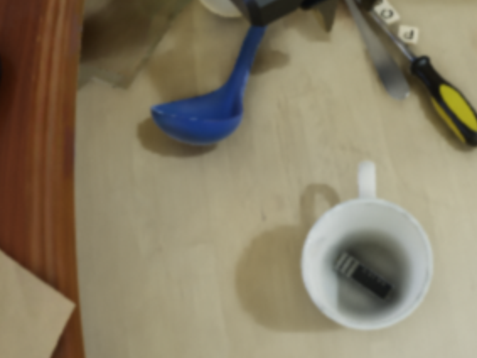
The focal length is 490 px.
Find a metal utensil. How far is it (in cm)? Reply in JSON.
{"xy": [381, 63], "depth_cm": 43.7}
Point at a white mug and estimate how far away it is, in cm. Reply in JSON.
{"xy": [395, 230], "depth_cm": 35.4}
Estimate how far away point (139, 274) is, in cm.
42.3
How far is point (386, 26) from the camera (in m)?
0.438
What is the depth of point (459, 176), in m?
0.410
